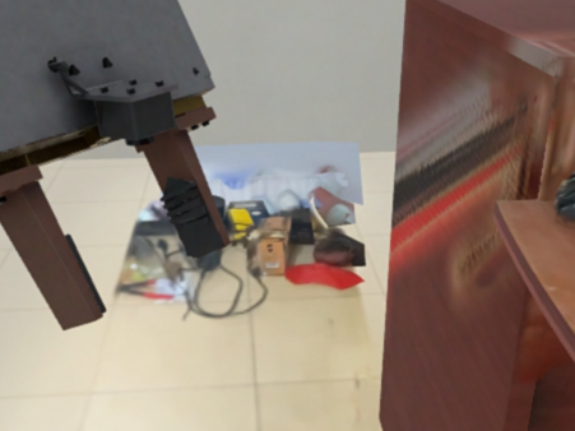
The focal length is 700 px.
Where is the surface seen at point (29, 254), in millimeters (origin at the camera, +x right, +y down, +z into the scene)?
(-106, 16, 289)

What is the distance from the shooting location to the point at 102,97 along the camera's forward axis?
0.916 ft

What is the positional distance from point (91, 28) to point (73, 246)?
9.8cm

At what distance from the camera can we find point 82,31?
304mm

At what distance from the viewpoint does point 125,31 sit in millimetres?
321

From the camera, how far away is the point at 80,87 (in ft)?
0.936

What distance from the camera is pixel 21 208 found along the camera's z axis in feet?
0.913

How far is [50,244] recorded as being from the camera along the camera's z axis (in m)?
0.277

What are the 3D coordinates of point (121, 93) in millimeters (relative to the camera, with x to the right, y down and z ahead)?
(-66, -49, 280)

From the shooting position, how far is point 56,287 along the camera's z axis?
288mm

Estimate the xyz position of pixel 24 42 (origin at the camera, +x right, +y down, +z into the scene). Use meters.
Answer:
(-0.106, -0.070, 0.282)

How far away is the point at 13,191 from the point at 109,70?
69mm

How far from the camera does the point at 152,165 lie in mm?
355

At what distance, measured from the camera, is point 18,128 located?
27.0 cm

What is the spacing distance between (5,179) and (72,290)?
0.051 m
